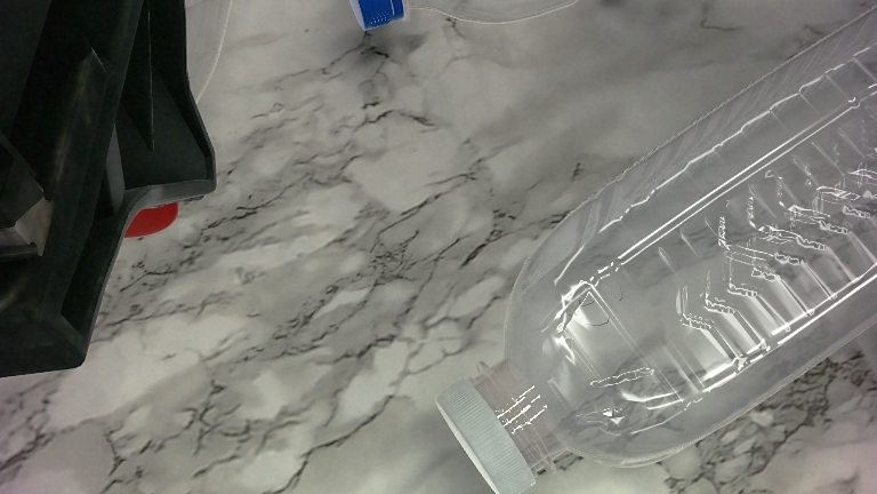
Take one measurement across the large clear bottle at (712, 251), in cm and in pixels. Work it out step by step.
True span: about 7.8 cm
Endpoints: (646, 154), (798, 377)
Span in the image = sqrt((798 - 646)^2 + (377 - 154)^2) = 270 px
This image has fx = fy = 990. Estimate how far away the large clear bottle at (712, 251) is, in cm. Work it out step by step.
Distance = focal length * true span / span in the image = 990 * 7.8 / 270 = 28.6 cm
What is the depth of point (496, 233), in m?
0.375
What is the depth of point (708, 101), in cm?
39.2
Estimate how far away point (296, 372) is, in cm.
35.8
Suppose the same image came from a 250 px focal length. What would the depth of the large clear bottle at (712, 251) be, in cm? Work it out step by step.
Distance = focal length * true span / span in the image = 250 * 7.8 / 270 = 7.2 cm
